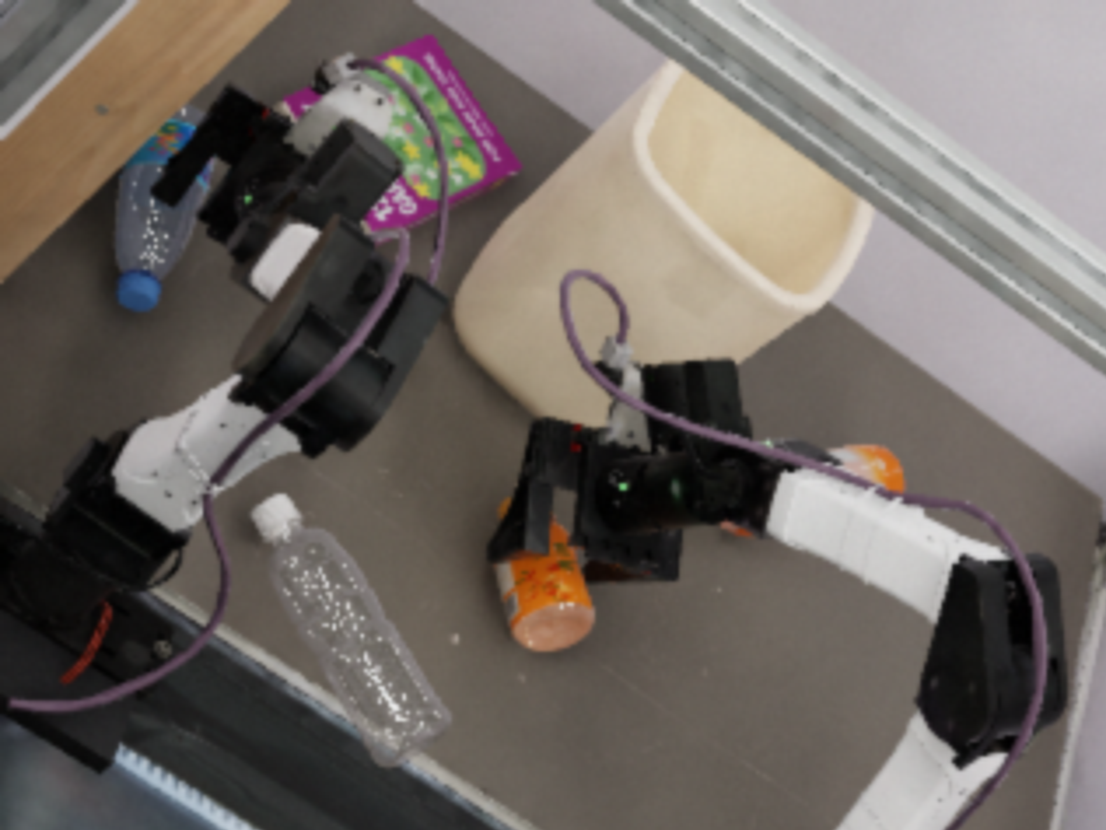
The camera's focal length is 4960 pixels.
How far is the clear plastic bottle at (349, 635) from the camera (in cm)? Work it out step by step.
Physical size ≈ 20.0 cm
Opposite edges: (278, 521), (421, 752)
Size in the image = √((421 − 278)² + (752 − 521)²) = 272 px
Distance = focal length × physical size ÷ size in the image = 4960 × 20.0 ÷ 272 = 364.7 cm
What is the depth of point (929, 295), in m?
4.19
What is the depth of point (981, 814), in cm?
400.6
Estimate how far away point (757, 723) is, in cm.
388.4
